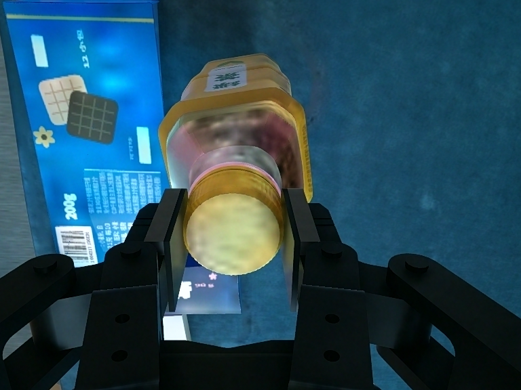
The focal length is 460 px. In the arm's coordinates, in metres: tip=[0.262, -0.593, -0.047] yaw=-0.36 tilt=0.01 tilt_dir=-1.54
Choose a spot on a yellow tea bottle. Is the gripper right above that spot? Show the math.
Yellow tea bottle: at (219, 130)
Where the gripper would land: (235, 190)
Error right in the image ≈ -0.006 m
Error up in the image ≈ 0.021 m
Image right, in the arm's axes = (cos(yaw), sin(yaw)) = (cos(-0.36), sin(-0.36)) = (0.936, -0.352)
Image up, in the arm's axes = (-sin(yaw), cos(yaw)) = (0.352, 0.936)
Move = error right × image right + error up × image up = -0.006 × (0.936, -0.352) + 0.021 × (0.352, 0.936) = (0.002, 0.022) m
Goal = tip + move = (0.262, -0.593) + (0.002, 0.022) = (0.264, -0.571) m
Distance to move = √(0.002² + 0.022²) = 0.022 m
Lined up (within 0.02 m)? 0.022 ≥ 0.02, so no
